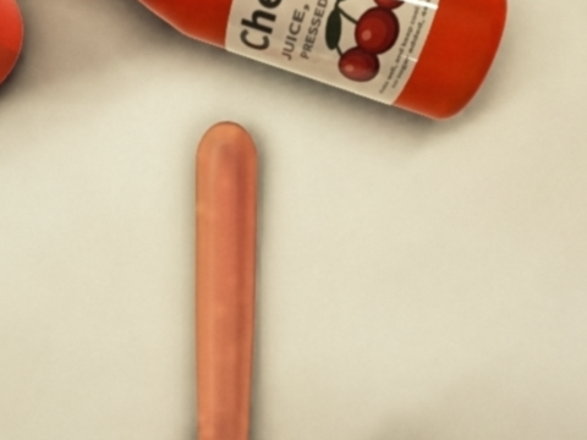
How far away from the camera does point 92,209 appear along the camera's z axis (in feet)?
0.452

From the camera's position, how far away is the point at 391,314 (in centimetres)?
14.3

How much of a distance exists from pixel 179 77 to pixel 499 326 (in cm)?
9.6

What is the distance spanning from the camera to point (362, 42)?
0.370 ft

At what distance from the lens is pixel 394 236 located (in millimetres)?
143

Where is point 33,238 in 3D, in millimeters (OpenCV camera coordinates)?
(-62, 4, 137)

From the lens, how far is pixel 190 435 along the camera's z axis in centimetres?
14.1

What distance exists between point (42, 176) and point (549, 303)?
4.87 inches

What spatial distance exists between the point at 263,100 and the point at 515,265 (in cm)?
7.1

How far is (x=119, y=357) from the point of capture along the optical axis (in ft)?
0.456

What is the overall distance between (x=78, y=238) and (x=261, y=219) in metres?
0.043

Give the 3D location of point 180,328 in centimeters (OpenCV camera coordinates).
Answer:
(-2.7, 2.4, 14.0)

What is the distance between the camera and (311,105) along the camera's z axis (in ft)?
0.463

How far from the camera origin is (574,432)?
0.482 ft
